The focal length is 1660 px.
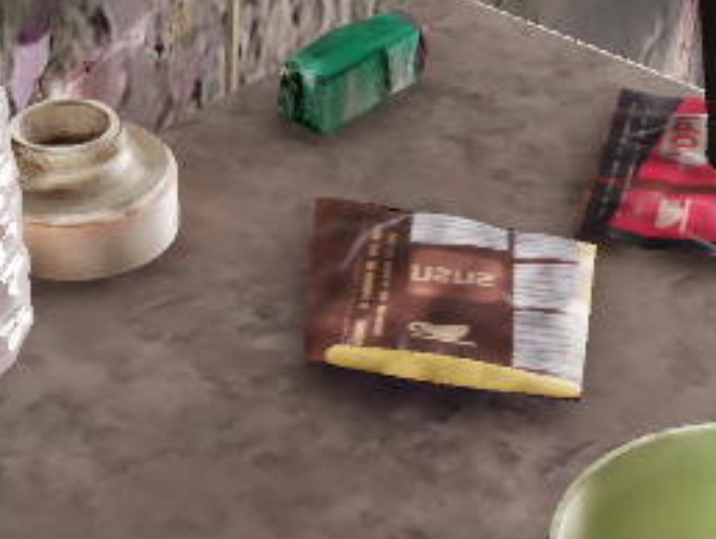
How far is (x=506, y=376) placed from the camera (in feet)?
1.247

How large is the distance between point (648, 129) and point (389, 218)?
94 millimetres

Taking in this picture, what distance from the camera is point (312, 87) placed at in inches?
19.26

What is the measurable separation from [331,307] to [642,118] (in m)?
0.143

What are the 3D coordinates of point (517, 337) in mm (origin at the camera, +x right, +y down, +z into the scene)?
(39, 17, 402)

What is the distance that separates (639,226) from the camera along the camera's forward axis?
458mm

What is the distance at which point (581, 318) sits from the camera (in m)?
0.413

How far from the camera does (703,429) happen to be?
0.852 feet

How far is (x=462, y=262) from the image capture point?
1.426ft

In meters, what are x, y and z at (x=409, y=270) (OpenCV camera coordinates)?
(0.013, 0.000, 0.429)

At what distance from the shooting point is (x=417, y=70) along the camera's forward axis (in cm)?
52.4

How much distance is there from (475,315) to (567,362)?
29 mm

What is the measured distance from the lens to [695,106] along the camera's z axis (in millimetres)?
511

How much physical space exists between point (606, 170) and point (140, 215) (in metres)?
0.140
